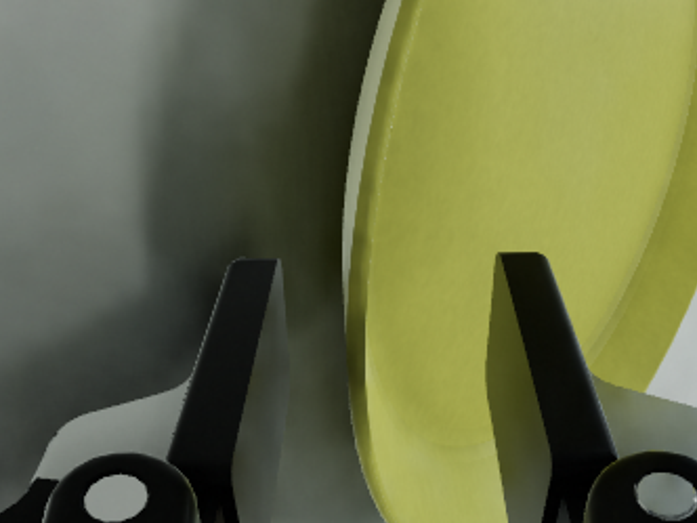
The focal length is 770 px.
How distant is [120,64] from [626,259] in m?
0.17

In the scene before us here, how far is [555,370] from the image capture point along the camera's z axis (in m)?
0.07

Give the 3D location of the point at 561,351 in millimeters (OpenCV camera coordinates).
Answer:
(21, 9, 73)

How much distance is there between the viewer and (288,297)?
0.11m

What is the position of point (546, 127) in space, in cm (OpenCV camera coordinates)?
(3.8, -2.5, 14.1)

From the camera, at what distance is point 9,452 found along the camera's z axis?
8.1 centimetres

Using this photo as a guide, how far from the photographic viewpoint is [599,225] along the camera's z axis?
0.18 m

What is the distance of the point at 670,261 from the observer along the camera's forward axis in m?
0.21

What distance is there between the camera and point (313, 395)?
4.81 inches

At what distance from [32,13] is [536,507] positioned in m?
0.07

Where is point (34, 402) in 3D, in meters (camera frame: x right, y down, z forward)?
(-0.036, 0.017, 0.082)

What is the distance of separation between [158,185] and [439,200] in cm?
5.1

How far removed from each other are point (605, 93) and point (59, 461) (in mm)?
135

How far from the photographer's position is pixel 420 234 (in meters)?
0.12

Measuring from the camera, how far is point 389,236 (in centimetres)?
11.3

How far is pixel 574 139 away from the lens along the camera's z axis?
15.3 cm
